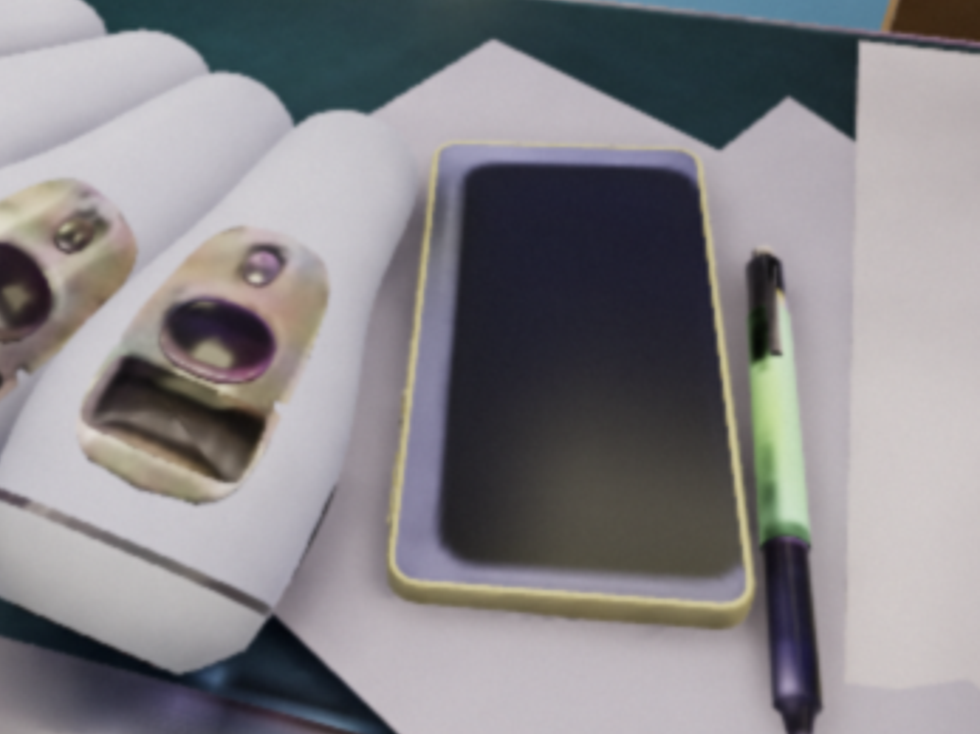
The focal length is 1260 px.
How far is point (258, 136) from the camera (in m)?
0.367
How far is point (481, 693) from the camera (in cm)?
26.4
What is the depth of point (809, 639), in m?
0.264
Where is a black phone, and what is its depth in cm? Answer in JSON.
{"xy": [622, 461], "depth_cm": 29.9}
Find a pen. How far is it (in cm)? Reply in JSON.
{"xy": [783, 605], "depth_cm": 27.0}
